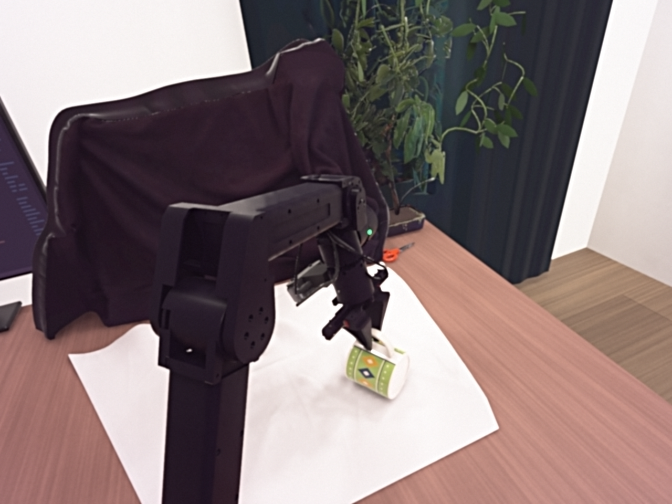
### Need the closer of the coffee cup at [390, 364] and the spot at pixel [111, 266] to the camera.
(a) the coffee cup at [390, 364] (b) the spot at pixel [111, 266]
a

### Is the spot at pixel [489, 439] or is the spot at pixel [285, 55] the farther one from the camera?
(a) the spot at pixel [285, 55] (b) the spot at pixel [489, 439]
a

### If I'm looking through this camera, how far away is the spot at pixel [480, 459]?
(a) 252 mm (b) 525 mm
b

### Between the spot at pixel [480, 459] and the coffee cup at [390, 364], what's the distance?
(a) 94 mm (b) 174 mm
b

